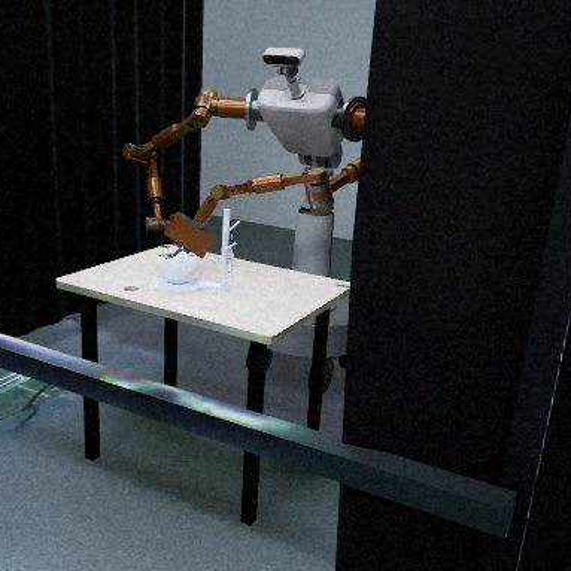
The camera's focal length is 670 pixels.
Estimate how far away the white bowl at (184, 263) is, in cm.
208.8
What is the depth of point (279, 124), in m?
2.567
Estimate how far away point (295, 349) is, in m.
2.780
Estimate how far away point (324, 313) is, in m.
2.247
